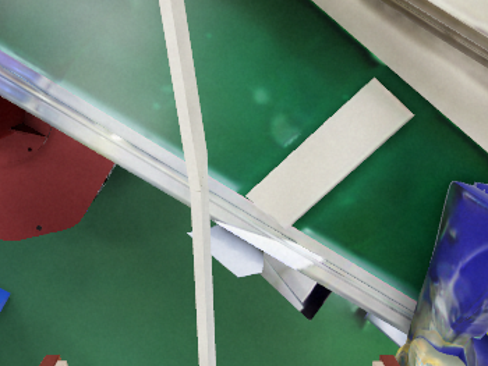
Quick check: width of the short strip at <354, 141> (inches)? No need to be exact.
It measures about 2 inches.
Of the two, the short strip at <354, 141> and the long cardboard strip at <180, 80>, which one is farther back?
It's the short strip.
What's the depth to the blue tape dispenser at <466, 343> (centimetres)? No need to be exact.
Roughly 38 centimetres.
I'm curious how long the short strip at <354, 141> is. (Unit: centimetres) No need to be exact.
I'd put the short strip at <354, 141> at 14 centimetres.
